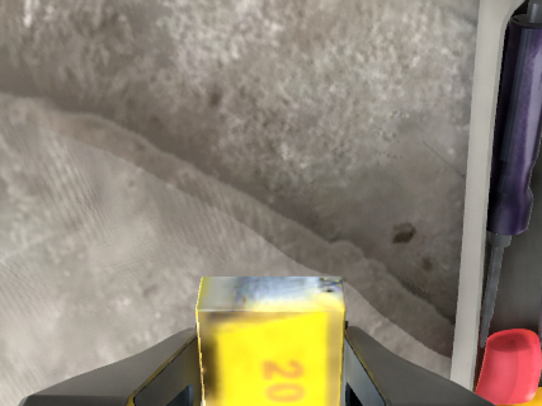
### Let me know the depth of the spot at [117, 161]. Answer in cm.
26.4 cm.

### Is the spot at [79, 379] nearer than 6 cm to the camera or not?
No.

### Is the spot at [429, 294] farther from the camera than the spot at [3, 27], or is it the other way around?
The spot at [429, 294].

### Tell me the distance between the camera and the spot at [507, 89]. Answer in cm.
26.0 cm.

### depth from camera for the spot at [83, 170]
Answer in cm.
26.4 cm.

